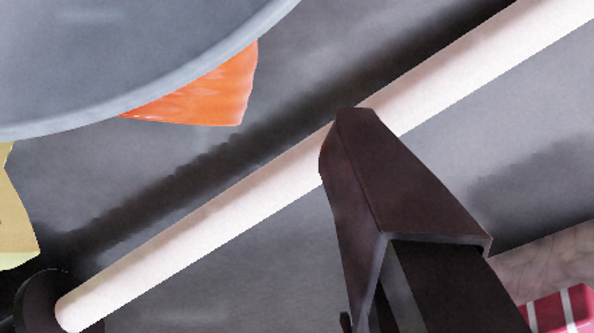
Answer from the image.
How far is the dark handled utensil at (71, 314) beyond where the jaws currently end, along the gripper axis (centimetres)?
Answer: 1.6 centimeters
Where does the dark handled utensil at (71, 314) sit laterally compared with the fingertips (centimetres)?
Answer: 1.8 centimeters to the left
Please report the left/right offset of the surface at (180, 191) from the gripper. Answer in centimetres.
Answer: 0.6 centimeters to the right
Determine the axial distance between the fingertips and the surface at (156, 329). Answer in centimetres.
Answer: 3.0 centimeters
